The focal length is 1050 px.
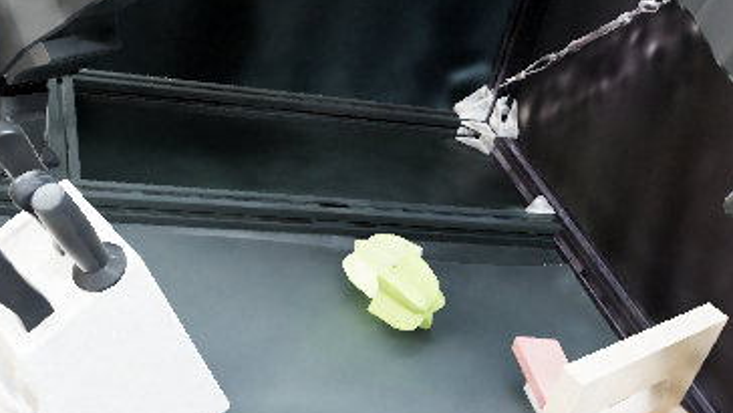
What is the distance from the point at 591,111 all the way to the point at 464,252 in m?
0.160

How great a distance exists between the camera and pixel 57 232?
41.6 centimetres

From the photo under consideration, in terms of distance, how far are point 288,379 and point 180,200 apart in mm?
163

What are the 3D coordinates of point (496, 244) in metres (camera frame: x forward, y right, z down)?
(0.816, 0.100, 0.029)

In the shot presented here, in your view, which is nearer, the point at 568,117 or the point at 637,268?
the point at 637,268

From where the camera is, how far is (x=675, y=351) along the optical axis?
506mm

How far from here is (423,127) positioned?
0.942m

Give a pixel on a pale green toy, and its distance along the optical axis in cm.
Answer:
(401,291), 65.8 cm

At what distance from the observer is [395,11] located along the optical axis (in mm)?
887

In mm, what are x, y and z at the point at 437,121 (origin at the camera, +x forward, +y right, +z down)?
(937, 64, -76)

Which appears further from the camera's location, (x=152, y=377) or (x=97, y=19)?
(x=97, y=19)

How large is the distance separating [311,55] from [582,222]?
26.7 centimetres

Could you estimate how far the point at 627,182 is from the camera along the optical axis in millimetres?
791

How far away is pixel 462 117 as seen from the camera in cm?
94.6

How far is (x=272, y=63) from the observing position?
0.893 meters

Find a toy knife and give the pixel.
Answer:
(5,285)

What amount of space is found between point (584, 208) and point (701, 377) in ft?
0.602

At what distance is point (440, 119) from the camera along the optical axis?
3.071 ft

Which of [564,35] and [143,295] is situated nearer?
[143,295]
